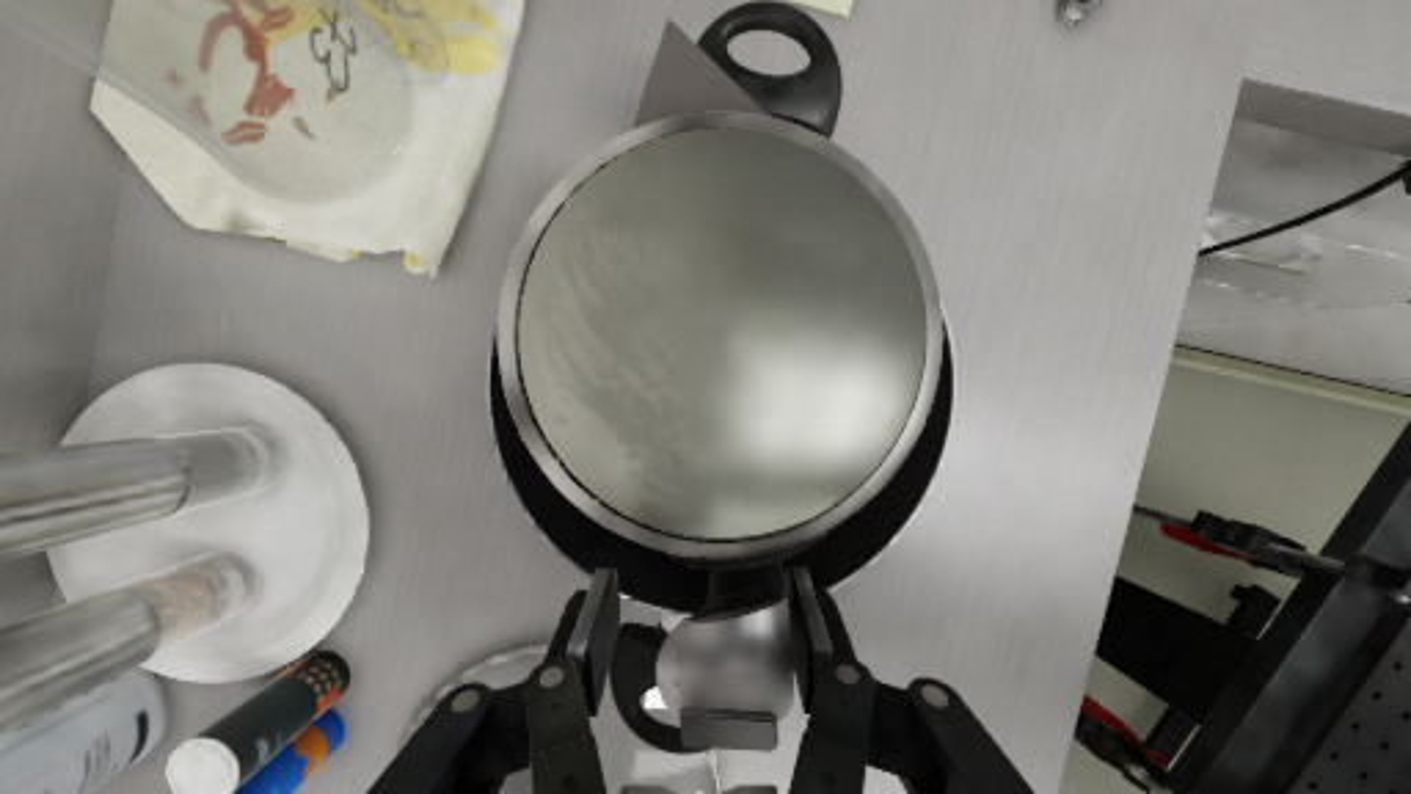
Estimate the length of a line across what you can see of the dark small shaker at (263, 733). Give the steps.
Actual size ~ 3.7 cm
Endpoints: (242, 703), (277, 752)
Size in pixels = sqrt((277 - 242)**2 + (752 - 703)**2) = 60 px
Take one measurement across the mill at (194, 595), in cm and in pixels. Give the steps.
Actual size ~ 4.8 cm
Endpoints: (179, 564), (211, 628)
Size in pixels = sqrt((211 - 179)**2 + (628 - 564)**2) = 72 px
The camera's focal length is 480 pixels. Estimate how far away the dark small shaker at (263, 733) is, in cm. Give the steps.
Distance = focal length * actual size / size in pixels = 480 * 3.7 / 60 = 29.6 cm
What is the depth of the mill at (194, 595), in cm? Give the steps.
Distance = focal length * actual size / size in pixels = 480 * 4.8 / 72 = 32.0 cm
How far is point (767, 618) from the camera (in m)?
0.126
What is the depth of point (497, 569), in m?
0.356
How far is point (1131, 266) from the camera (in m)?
0.350
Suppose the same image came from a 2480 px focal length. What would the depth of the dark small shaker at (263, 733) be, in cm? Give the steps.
Distance = focal length * actual size / size in pixels = 2480 * 3.7 / 60 = 152.9 cm
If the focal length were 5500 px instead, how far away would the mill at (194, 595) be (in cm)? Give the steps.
Distance = focal length * actual size / size in pixels = 5500 * 4.8 / 72 = 366.7 cm
